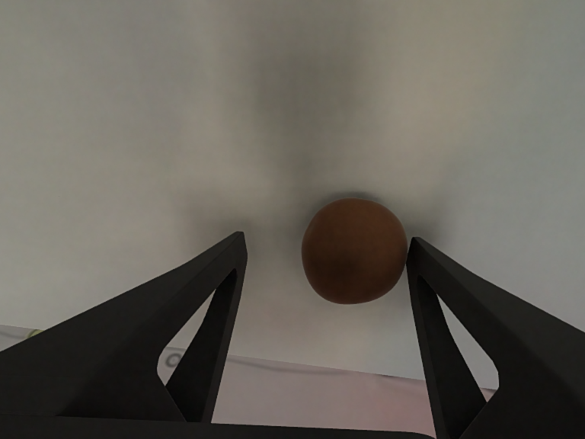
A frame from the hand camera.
From where the picture was taken, the surface at column 525, row 403 is about 1.9 inches away.
The surface at column 493, row 354 sits 2.3 inches from the camera.
The surface at column 520, row 320 is at a depth of 2.2 inches.
From where the picture was taken, the surface at column 400, row 274 is about 4.1 inches away.
Comparing how far the surface at column 112, row 400 and the surface at column 358, row 226 are from the camera, the farther is the surface at column 358, row 226.
The camera sees the surface at column 219, row 342 at a depth of 3.9 inches.
